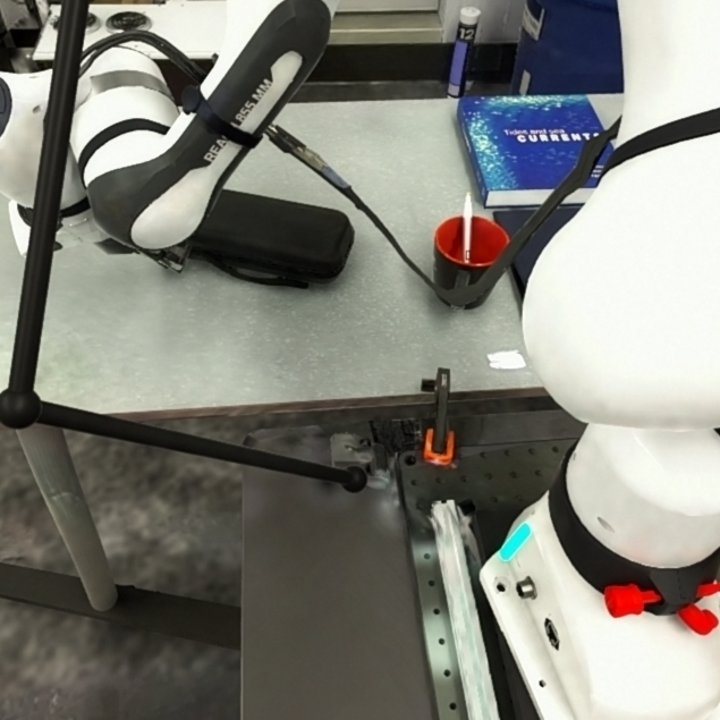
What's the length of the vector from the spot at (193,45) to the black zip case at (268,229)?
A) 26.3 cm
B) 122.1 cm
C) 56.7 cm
B
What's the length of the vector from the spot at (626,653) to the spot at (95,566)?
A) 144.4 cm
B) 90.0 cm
B
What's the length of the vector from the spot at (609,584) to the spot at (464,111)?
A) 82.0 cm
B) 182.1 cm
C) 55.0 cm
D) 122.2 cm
A
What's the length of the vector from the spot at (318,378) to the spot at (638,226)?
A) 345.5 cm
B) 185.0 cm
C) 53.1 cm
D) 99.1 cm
C
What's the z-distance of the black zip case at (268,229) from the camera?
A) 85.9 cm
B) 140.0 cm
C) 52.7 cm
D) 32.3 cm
A
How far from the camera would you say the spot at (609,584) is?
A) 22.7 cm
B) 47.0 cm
B
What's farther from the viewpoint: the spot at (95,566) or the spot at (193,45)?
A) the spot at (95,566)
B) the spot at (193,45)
B
